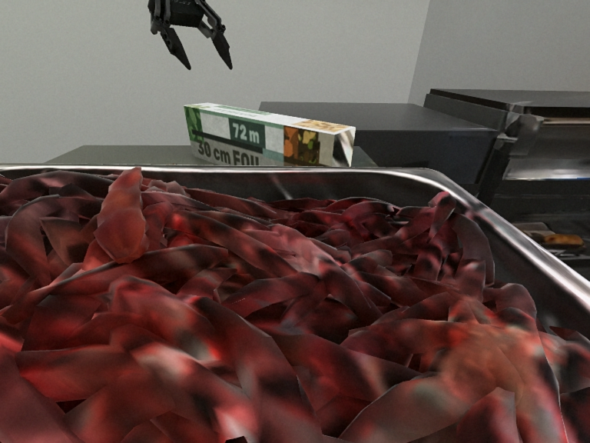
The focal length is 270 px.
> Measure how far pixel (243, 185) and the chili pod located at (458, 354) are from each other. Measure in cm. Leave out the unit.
15.3
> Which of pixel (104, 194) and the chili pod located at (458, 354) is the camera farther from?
pixel (104, 194)
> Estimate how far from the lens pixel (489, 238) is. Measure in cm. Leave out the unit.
12.2
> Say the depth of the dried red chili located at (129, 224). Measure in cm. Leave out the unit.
6.4
